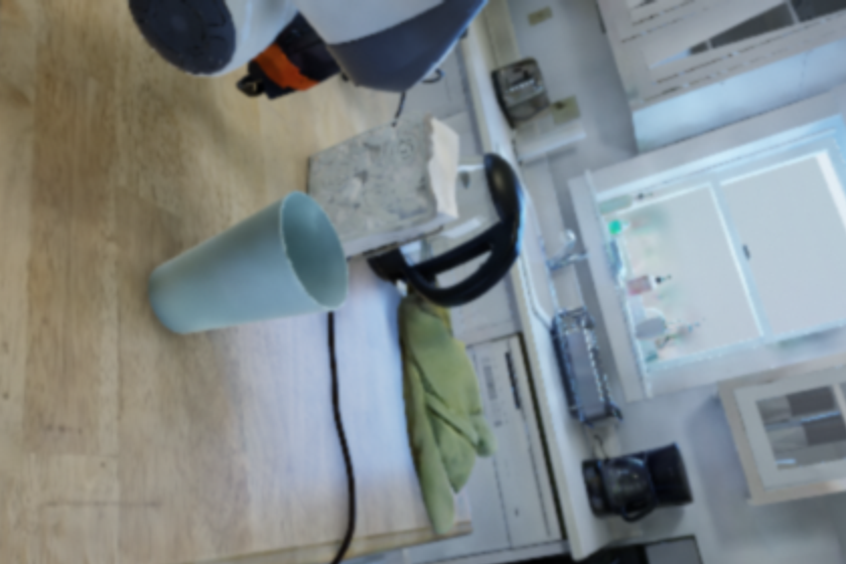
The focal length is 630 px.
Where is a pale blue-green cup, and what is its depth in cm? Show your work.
Position in the image: (240, 280)
Opposite edges: (149, 276), (341, 246)
Apparent size = √((341 - 149)² + (276 - 246)²) = 194 px
True size ≈ 14.3 cm
Depth = focal length × true size / apparent size = 630 × 14.3 / 194 = 46.4 cm
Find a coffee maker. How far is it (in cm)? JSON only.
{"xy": [673, 486], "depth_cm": 199.3}
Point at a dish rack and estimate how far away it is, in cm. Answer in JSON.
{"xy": [587, 391], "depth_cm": 207.6}
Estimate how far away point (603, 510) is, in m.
2.027
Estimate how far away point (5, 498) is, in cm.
33.3
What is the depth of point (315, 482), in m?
0.611
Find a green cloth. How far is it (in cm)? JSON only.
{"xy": [450, 464], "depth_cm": 84.8}
